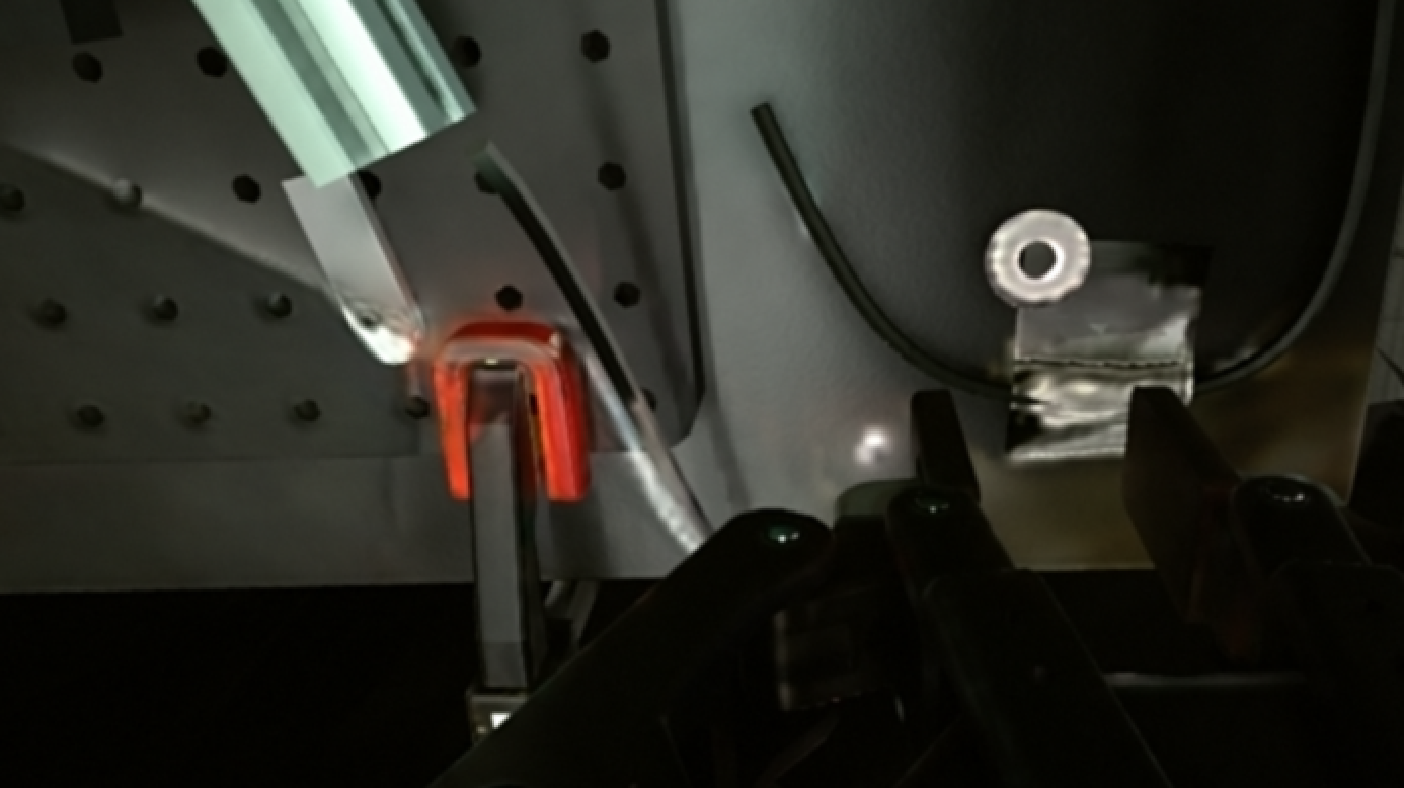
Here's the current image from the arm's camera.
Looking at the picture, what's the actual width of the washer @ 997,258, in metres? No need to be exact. Something like 0.02 metres.
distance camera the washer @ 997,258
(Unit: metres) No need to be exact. About 0.22 metres from the camera.
